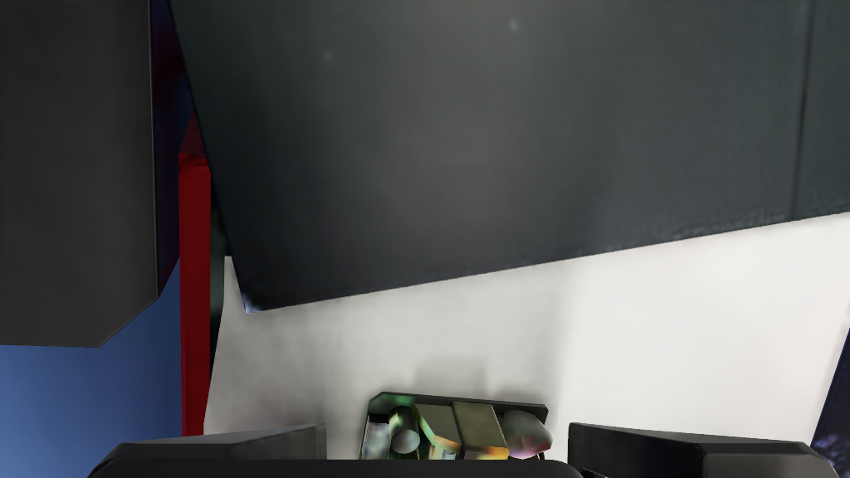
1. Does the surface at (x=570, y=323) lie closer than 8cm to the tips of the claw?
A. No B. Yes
B. Yes
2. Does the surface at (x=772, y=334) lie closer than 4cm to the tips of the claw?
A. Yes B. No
B. No
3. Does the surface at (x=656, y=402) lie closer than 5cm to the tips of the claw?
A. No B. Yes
A. No
